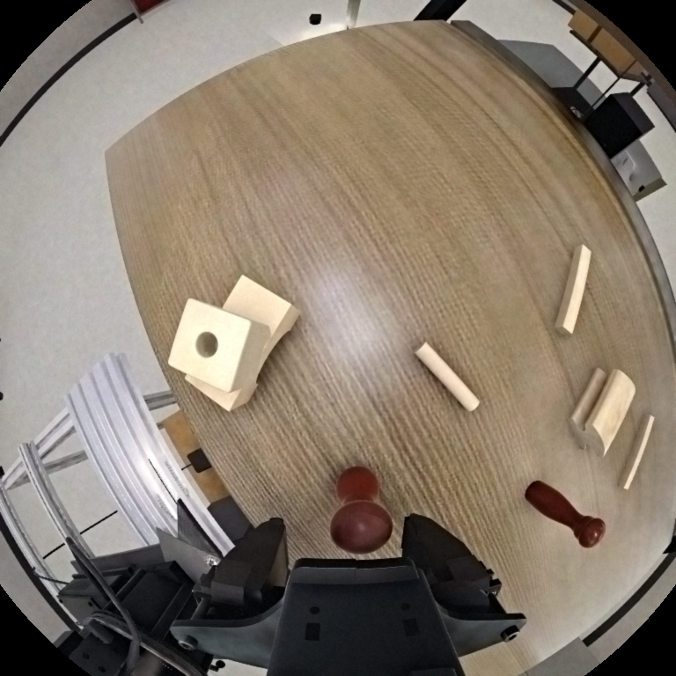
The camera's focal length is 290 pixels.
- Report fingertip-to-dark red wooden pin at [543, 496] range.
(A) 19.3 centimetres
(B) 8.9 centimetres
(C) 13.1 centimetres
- C
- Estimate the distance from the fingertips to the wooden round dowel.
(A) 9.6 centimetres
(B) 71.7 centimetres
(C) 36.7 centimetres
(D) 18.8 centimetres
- A
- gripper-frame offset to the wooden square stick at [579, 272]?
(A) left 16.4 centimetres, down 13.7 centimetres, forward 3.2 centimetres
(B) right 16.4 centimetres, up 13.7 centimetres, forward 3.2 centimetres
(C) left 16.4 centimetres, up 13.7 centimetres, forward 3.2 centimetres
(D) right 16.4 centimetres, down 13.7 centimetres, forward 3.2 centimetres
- B
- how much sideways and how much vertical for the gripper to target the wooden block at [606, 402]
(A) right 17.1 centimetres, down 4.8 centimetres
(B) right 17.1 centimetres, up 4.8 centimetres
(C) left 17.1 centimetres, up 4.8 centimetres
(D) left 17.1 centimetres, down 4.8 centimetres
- B
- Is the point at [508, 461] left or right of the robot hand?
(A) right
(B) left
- A
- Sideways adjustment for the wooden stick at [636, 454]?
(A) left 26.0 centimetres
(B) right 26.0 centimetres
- B
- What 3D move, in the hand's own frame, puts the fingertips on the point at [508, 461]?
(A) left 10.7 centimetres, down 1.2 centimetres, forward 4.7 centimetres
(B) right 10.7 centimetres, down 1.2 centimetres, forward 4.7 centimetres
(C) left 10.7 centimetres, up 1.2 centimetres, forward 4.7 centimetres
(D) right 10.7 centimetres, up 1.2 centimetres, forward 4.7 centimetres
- D
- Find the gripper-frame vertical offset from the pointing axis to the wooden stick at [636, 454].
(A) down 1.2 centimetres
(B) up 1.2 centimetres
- A
